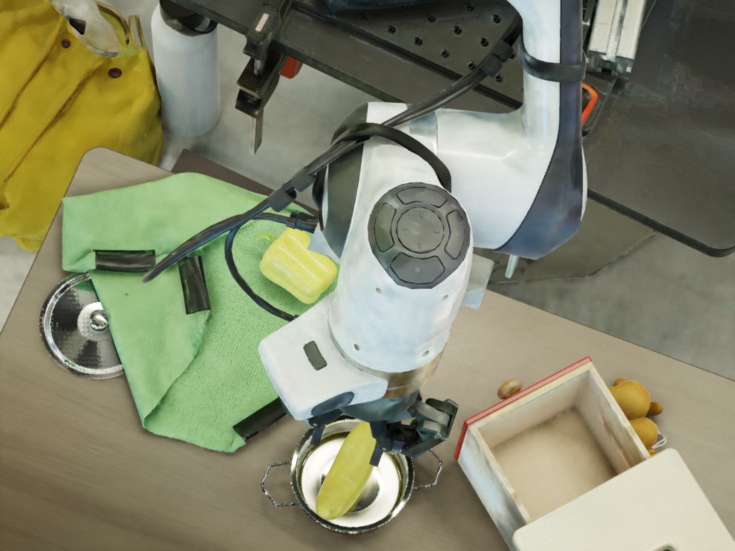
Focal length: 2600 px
The spot at (281, 482) has a depth from the camera of 2.10 metres.
The yellow pepper at (302, 279) has a depth from the camera of 2.12 metres.
Of the spot at (187, 26) and the yellow banana at (347, 485), nearest the camera position is the yellow banana at (347, 485).
The spot at (611, 515) has a depth from the camera of 1.99 metres.
When the spot at (659, 317) and the spot at (295, 193) are compared by camera distance, the farther is the spot at (659, 317).
The distance from the camera to the spot at (598, 96) is 2.23 metres.
Measured in 3D, the distance from the spot at (187, 26) to the yellow pepper at (302, 279) is 0.67 metres.
The scene depth at the spot at (247, 37) is 2.19 metres.
